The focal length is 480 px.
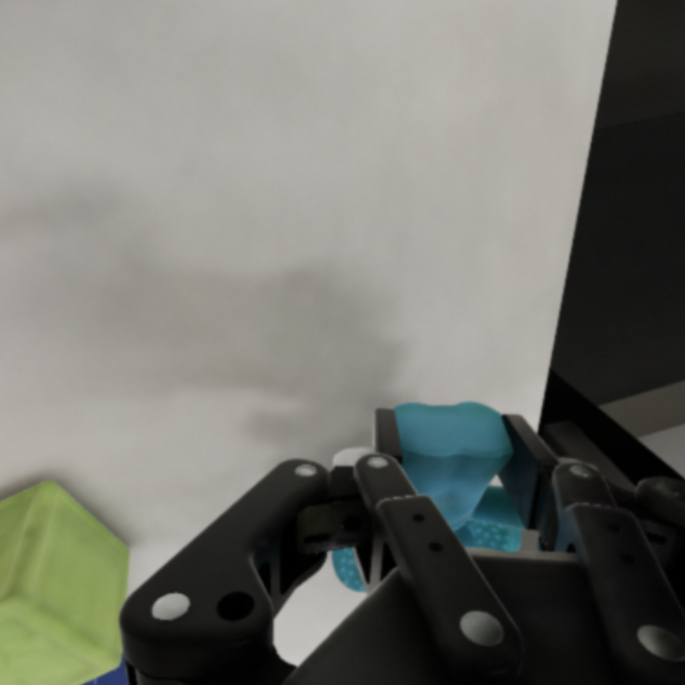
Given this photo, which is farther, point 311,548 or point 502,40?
point 502,40

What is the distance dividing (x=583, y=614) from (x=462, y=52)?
6.09 inches

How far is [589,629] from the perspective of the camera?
2.86 inches

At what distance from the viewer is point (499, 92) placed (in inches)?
6.43

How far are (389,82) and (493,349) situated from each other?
0.12 metres

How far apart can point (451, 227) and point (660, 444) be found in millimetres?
1451

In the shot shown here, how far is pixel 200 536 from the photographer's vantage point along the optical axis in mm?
88

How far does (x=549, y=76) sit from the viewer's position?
166mm

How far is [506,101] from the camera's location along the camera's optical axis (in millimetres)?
165

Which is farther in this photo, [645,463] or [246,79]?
[645,463]

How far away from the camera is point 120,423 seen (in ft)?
0.59

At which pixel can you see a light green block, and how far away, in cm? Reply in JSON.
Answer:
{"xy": [21, 626], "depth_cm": 14.2}

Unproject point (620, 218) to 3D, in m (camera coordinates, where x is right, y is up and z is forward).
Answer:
(0.398, 0.174, 0.705)

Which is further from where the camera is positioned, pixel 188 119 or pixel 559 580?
pixel 188 119

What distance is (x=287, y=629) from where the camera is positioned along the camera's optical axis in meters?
0.28

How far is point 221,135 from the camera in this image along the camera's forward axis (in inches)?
5.75

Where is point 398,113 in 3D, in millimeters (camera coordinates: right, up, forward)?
(18, 71, 157)

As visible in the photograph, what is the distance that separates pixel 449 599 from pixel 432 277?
137mm
